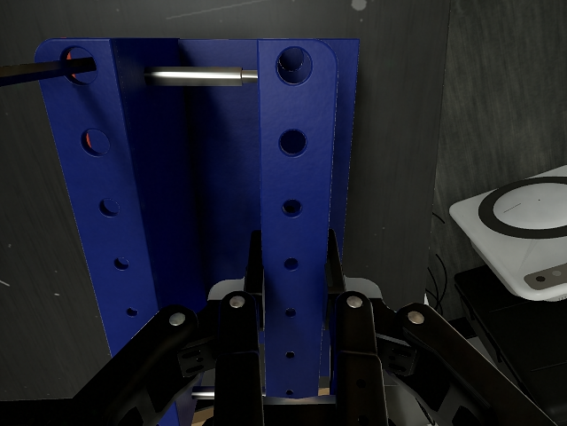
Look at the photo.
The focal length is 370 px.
what depth is the surface at <364, 412> at
about 0.087 m
How far is the surface at <475, 201> from me, looking through this camera?
about 1.205 m
Is it the surface at <485, 310> or the surface at <403, 165> that's closer to the camera?
the surface at <403, 165>
Can you tell how much farther the camera is from the surface at <565, 225> than from the surface at <216, 33>?
about 0.769 m
